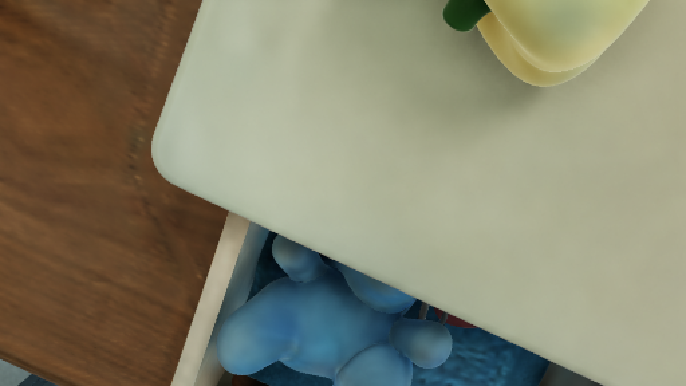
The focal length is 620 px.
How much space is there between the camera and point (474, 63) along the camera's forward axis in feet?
0.412

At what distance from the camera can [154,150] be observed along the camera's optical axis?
0.450 ft

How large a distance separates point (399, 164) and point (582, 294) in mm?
48

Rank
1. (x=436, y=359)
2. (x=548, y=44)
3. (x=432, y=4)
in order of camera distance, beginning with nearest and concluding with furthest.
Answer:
(x=548, y=44)
(x=432, y=4)
(x=436, y=359)

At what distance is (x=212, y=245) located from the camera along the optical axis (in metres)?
0.249

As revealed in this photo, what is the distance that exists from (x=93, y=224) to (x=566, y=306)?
19.3 centimetres

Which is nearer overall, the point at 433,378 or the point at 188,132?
the point at 188,132

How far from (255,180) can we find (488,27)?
0.059 m

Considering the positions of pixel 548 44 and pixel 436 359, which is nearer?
pixel 548 44

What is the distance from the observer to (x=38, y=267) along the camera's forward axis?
25.9 centimetres

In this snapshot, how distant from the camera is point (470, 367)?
7.87 inches

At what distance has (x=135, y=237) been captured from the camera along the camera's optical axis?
0.252 metres

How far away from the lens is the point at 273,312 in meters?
0.161

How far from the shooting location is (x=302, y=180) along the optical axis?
5.30 inches

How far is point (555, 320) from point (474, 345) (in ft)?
0.211

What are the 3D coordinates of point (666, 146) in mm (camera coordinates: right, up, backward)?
(66, 9, -125)

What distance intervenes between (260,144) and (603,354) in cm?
8.8

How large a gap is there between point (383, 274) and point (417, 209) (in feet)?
0.054

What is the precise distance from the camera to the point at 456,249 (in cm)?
13.4

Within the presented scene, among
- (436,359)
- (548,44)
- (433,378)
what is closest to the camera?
(548,44)

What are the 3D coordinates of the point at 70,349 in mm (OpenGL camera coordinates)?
(-118, -67, -266)

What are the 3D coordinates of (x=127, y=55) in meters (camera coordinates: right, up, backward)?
(-0.083, 0.053, -0.236)

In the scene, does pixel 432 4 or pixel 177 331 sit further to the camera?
pixel 177 331
